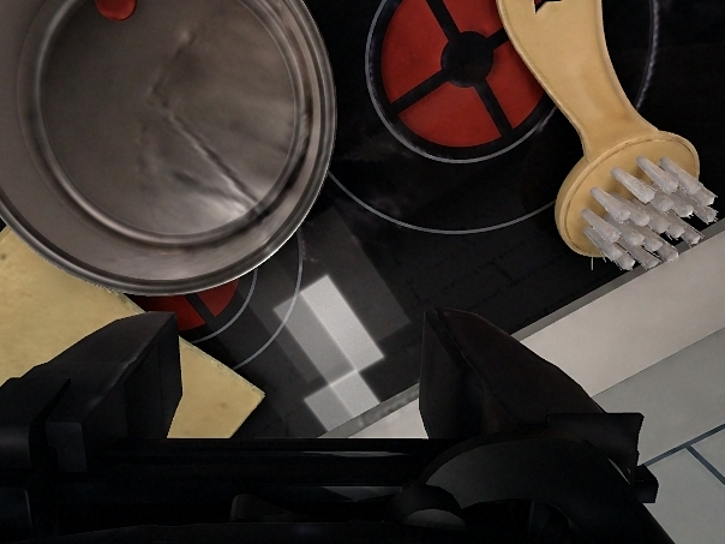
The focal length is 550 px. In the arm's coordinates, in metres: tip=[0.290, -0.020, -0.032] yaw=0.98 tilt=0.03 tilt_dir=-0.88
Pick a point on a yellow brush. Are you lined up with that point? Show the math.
Yellow brush: pixel (631, 185)
Spot straight below the gripper: (295, 260)
Offset right in the image ~ 0.090 m
Offset up in the image ~ 0.030 m
Image right, in the arm's axes = (cos(yaw), sin(yaw)) = (cos(0.98), sin(0.98)) = (0.557, 0.830)
Image up, in the arm's axes = (-sin(yaw), cos(yaw)) = (-0.830, 0.557)
Move = offset right * image right + offset up * image up = 0.090 * (0.557, 0.830) + 0.030 * (-0.830, 0.557) = (0.025, 0.091) m
Goal = tip + move = (0.290, -0.020) + (0.025, 0.091) = (0.315, 0.071) m
Length of the move = sqrt(0.025**2 + 0.091**2) = 0.094 m
Lined up (within 0.02 m)? 0.094 >= 0.02, so no
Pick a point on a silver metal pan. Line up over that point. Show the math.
Silver metal pan: pixel (139, 132)
Spot straight below the gripper: (295, 260)
Offset right in the image ~ -0.047 m
Offset up in the image ~ 0.042 m
Image right, in the arm's axes = (cos(yaw), sin(yaw)) = (cos(0.98), sin(0.98)) = (0.557, 0.830)
Image up, in the arm's axes = (-sin(yaw), cos(yaw)) = (-0.830, 0.557)
Move = offset right * image right + offset up * image up = -0.047 * (0.557, 0.830) + 0.042 * (-0.830, 0.557) = (-0.061, -0.016) m
Goal = tip + move = (0.290, -0.020) + (-0.061, -0.016) = (0.229, -0.036) m
Length of the move = sqrt((-0.061)**2 + (-0.016)**2) = 0.063 m
Lined up already (within 0.02 m)? 0.063 >= 0.02, so no
